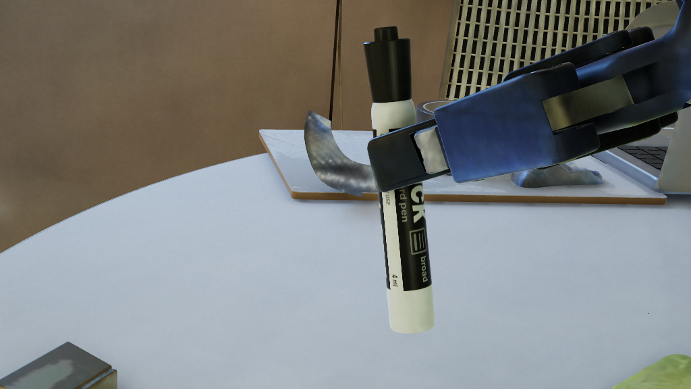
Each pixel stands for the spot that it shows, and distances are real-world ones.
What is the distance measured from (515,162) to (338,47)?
1.70 metres

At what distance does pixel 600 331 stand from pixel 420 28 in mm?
1713

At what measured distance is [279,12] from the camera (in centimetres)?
180.1

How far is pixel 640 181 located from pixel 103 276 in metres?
0.46

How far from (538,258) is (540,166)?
332 millimetres

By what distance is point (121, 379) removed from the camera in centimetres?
39.2

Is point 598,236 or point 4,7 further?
point 4,7

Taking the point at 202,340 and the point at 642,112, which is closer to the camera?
the point at 642,112

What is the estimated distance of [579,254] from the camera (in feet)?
1.95

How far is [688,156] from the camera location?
0.71 metres

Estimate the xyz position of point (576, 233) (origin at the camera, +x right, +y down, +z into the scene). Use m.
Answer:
(0.164, 0.027, 0.635)

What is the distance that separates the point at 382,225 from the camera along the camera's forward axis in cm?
35.2

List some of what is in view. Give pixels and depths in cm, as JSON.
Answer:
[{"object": "black dry erase marker", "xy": [403, 264], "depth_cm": 34.9}, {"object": "white slab", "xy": [302, 162], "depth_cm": 74.6}]

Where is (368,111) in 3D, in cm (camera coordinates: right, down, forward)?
(5.4, -19.2, 206.6)

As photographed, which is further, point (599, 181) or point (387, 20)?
point (387, 20)

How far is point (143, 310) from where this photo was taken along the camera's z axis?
1.515 feet

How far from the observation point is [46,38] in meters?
1.46

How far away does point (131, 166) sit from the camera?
5.382 ft
